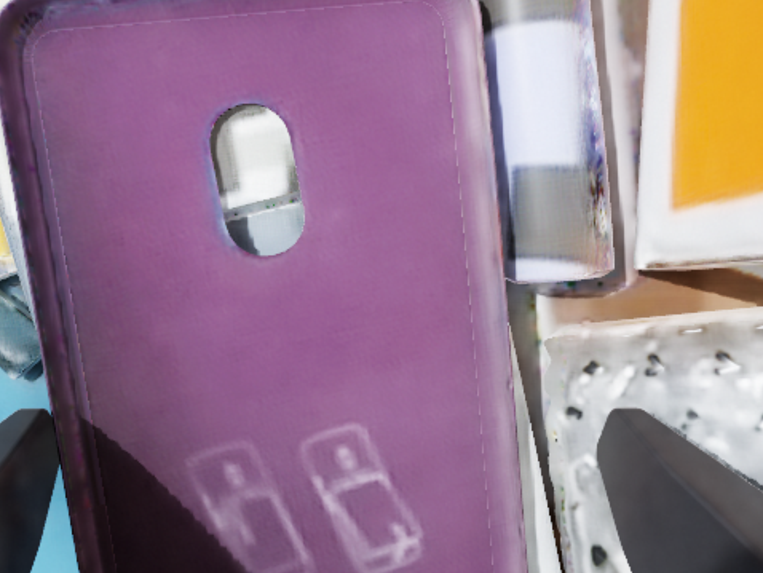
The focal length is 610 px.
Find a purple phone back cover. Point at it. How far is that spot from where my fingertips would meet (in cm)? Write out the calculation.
Where the fingertips would meet: pixel (329, 432), depth ≈ 9.7 cm
Purple phone back cover: pixel (237, 490), depth ≈ 10.1 cm
Ahead = object depth - fingertip depth = 10.1 - 9.7 = 0.4 cm
Right of the fingertips ≈ -1.5 cm
Down from the fingertips ≈ 1.0 cm
Distance = sqrt(ahead^2 + right^2 + down^2) = sqrt(0.4^2 + (-1.5)^2 + 1.0^2) = 1.8 cm
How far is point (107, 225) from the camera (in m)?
0.095
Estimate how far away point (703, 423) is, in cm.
9.3
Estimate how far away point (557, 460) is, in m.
0.111
